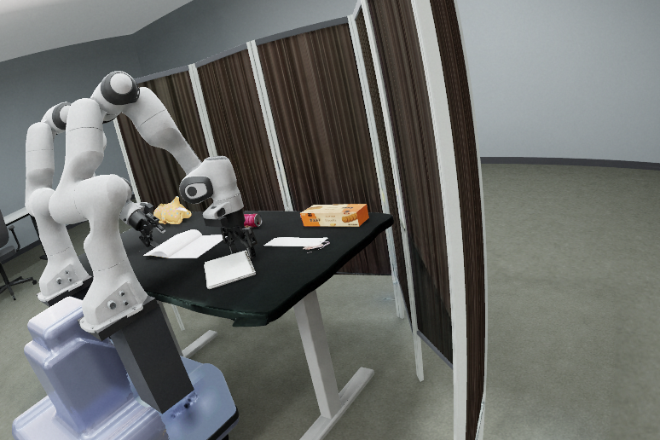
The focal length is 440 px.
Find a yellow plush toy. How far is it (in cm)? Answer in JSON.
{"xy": [172, 211], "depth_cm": 201.4}
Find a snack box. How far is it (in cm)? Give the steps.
Position in the image: (322, 217)
Endpoints: (300, 215), (368, 215)
Apparent span = 368 - 300 = 68 px
Real span ≈ 24.3 cm
Depth = focal length · real span / apparent span = 440 · 24.3 / 68 = 157.2 cm
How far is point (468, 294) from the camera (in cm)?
74.0
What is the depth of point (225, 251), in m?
1.522
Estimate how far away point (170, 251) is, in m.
1.614
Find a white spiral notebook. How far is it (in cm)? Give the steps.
Position in the image: (244, 266)
Endpoints: (205, 276), (251, 262)
Apparent span = √((251 - 205)² + (276 - 262)²) = 48 px
Real span ≈ 14.9 cm
Depth = focal length · real span / apparent span = 440 · 14.9 / 48 = 136.6 cm
